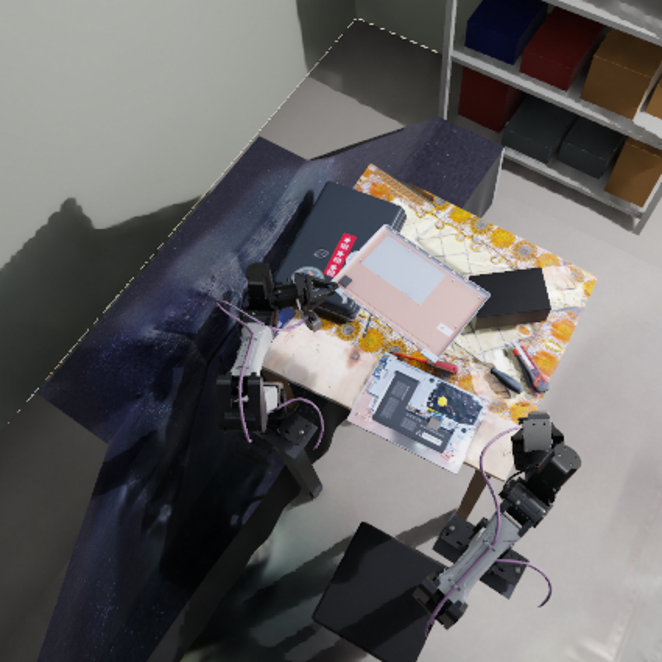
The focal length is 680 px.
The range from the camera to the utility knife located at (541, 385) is 6 feet.
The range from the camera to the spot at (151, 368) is 6 feet.
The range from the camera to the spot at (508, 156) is 10 feet.
